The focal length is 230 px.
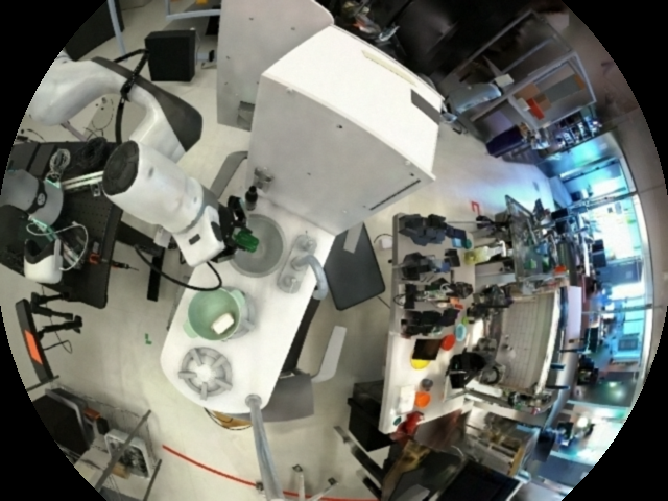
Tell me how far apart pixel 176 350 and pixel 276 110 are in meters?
0.564

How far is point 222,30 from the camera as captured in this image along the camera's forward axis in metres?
0.319

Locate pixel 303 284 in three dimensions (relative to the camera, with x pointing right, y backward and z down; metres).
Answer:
(-0.081, -0.603, 0.089)

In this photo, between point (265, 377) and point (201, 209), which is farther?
point (265, 377)

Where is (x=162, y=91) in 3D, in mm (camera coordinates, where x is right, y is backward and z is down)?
(-249, -216, -230)

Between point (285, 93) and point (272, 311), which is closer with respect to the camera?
point (285, 93)

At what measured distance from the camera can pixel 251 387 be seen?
50.0 centimetres

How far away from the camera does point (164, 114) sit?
0.224m

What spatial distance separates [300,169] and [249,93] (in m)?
0.358

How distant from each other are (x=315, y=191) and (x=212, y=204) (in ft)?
0.737

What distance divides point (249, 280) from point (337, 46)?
0.546 metres

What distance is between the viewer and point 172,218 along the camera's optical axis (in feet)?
0.832

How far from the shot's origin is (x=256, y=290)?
55.3cm

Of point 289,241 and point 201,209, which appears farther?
point 289,241

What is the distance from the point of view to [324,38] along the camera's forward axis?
0.295 meters

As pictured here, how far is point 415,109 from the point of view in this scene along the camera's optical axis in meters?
0.338

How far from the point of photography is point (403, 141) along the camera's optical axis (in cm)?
30.5
